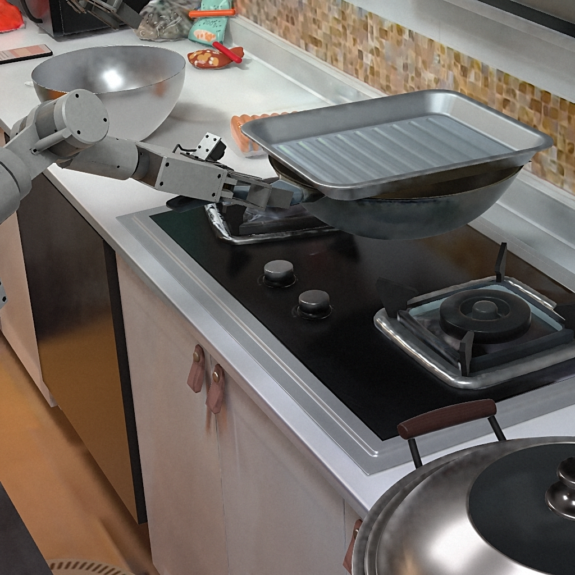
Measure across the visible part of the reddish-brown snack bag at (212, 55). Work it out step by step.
Actual span ≈ 11.8 cm
Edge pixels: (189, 61), (243, 48)
Apparent span = √((243 − 189)² + (61 − 48)²) = 56 px
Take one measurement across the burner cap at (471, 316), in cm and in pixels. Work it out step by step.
Actual span ≈ 11.7 cm
Edge pixels: (439, 316), (531, 316)
Apparent span = 531 − 439 = 92 px
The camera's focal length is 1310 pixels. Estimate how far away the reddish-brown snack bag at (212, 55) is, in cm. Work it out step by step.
Depth = focal length × actual span / apparent span = 1310 × 11.8 / 56 = 276.0 cm
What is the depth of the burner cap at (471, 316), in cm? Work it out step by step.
Depth = focal length × actual span / apparent span = 1310 × 11.7 / 92 = 166.6 cm
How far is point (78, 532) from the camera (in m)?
2.682
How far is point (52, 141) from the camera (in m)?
1.346
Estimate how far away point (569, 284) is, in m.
1.820
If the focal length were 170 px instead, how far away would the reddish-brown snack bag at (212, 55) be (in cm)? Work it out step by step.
Depth = focal length × actual span / apparent span = 170 × 11.8 / 56 = 35.8 cm
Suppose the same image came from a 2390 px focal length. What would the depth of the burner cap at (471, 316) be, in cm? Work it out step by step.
Depth = focal length × actual span / apparent span = 2390 × 11.7 / 92 = 303.9 cm
